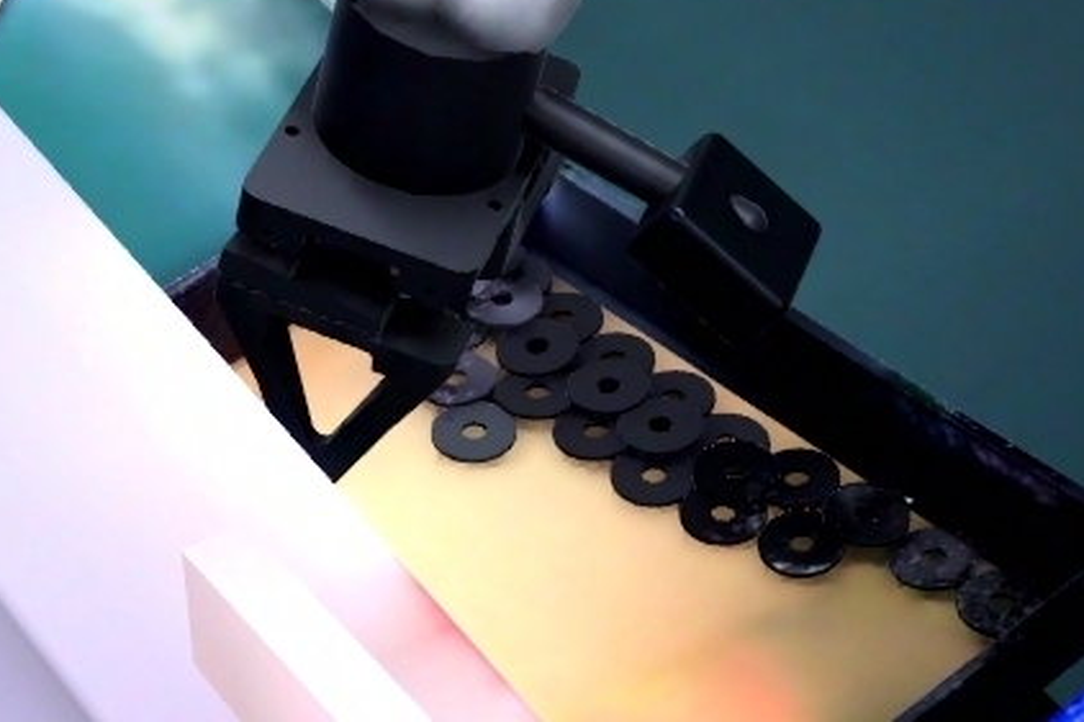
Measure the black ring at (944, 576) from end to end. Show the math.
True span ≈ 2.9 cm
Edges: (888, 558), (978, 558)
Span in pixels = 978 - 888 = 90 px
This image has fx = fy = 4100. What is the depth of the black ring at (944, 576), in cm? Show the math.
Distance from the camera = focal length · true span / span in pixels = 4100 · 2.9 / 90 = 132.1 cm
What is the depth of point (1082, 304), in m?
2.540
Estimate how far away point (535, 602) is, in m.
1.328
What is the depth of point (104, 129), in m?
1.526
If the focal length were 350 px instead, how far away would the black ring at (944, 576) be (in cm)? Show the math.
Distance from the camera = focal length · true span / span in pixels = 350 · 2.9 / 90 = 11.3 cm
